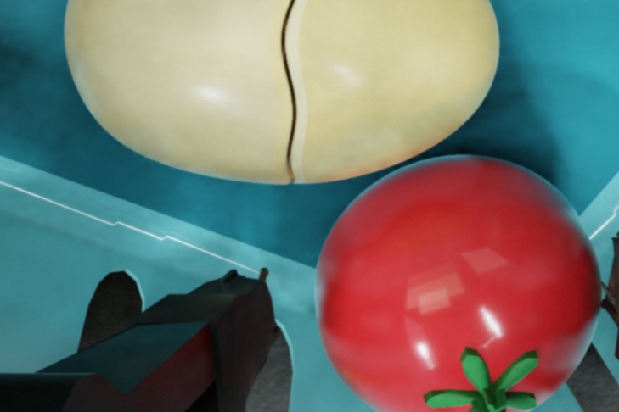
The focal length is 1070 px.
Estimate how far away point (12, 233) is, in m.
0.189
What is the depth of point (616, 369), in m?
0.212
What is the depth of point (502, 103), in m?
0.201
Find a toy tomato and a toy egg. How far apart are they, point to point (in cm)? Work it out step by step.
Toy tomato: pixel (456, 335), depth: about 17.1 cm
Toy egg: pixel (402, 32), depth: about 14.4 cm
Difference in the image plane: about 4.7 cm
Depth difference = 17.1 - 14.4 = 2.7 cm
Straight-line distance = sqrt(difference in the image plane^2 + depth difference^2) = sqrt(4.7^2 + 2.7^2) = 5.4 cm
